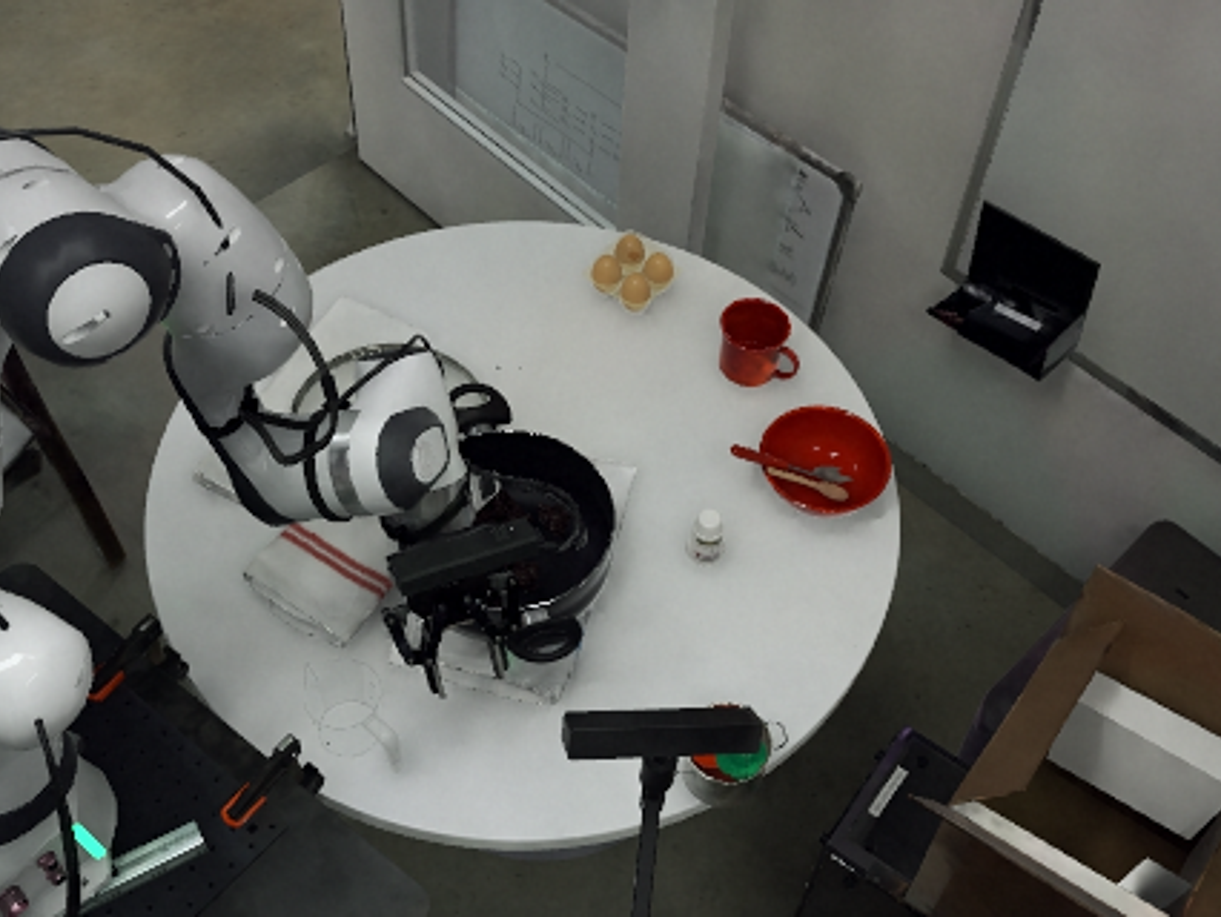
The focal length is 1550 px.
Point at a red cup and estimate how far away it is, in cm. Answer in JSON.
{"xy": [752, 325], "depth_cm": 202.5}
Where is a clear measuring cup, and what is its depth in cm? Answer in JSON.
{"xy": [333, 712], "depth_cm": 168.7}
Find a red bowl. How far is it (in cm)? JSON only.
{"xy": [812, 425], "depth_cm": 193.6}
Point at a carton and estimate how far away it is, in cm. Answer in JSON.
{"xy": [1130, 795], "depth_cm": 177.6}
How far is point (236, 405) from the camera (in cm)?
129.9
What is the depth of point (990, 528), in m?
2.705
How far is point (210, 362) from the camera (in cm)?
117.6
